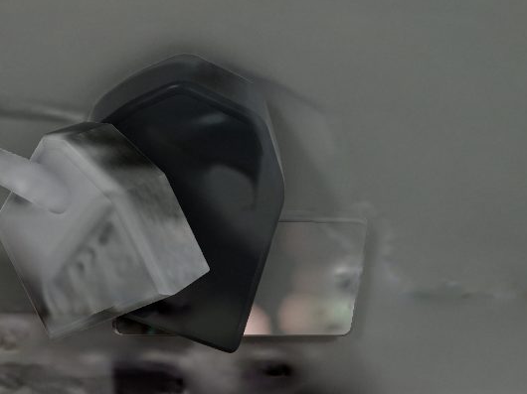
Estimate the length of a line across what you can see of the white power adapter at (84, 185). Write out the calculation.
Physical size ≈ 3.9 cm
Endpoints: (1, 240), (139, 150)
Size in pixels = √((139 − 1)² + (240 − 150)²) = 165 px
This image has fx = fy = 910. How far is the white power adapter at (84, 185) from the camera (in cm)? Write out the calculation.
Depth = focal length × physical size / size in pixels = 910 × 3.9 / 165 = 21.5 cm
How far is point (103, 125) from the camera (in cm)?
21.7
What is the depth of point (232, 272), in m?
0.25
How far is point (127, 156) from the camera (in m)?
0.21
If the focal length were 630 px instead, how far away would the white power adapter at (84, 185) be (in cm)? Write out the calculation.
Depth = focal length × physical size / size in pixels = 630 × 3.9 / 165 = 14.9 cm
